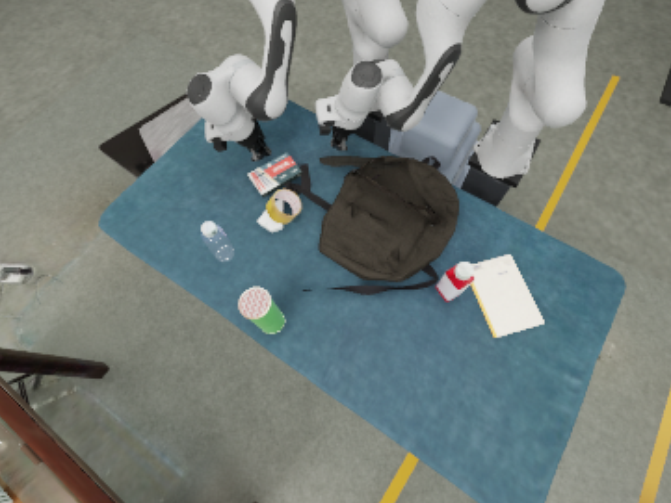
Estimate the distance between the camera and pixel column 571, row 457. Answer in millimeters. Don't use digits. One thousand five hundred fifty-one millimetres.
Estimate the distance between the camera and pixel column 261, row 238. Answer in millimeters. Don't use digits. One thousand one hundred thirty millimetres.
Estimate the distance between the camera and the white booklet @ column 510, row 286. Answer in millimeters. Don't use digits. One thousand thirty millimetres.
Estimate the distance between the camera and pixel column 181, row 316. Answer in millimeters. Don't use digits. One thousand eight hundred fifty-nine millimetres.
